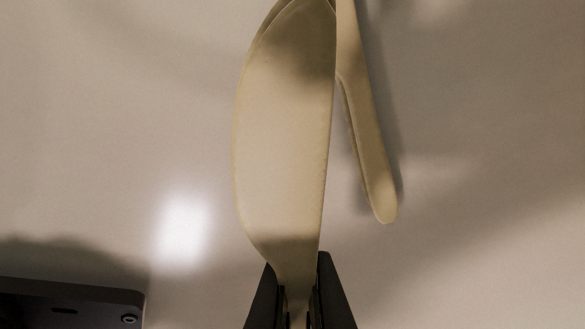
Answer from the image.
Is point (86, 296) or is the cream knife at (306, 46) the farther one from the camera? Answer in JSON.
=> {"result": "point (86, 296)"}
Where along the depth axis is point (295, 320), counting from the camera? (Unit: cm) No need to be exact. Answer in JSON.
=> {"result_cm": 12}
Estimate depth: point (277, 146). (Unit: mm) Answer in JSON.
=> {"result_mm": 70}
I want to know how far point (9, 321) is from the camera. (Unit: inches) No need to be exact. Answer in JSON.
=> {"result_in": 10}
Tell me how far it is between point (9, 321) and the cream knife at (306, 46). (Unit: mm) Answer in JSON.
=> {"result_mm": 269}
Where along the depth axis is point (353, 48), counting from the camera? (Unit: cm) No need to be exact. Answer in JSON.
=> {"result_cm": 15}
